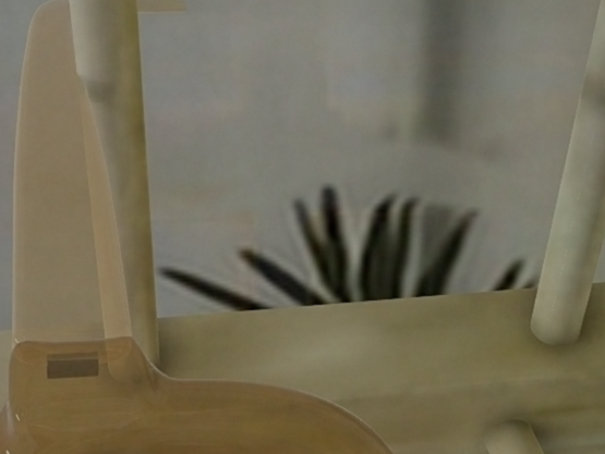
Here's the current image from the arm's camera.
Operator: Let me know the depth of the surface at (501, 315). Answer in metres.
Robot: 0.176 metres.
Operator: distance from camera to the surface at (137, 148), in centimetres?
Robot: 13.6 centimetres.
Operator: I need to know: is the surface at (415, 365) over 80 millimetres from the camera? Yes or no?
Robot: Yes.
